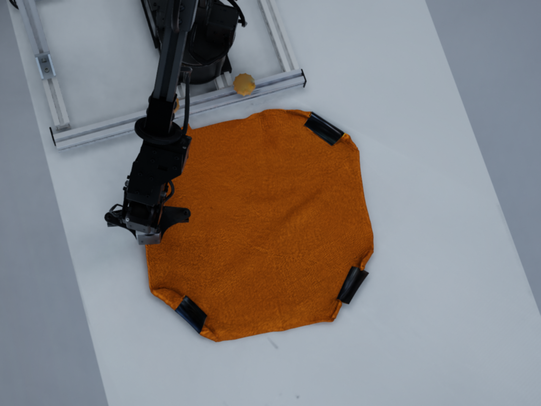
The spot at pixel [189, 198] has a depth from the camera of 45 in.
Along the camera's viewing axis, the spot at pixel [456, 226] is 46 in out.
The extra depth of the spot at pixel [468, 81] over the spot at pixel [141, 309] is 38 in.
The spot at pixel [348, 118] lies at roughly 48 in from the camera.
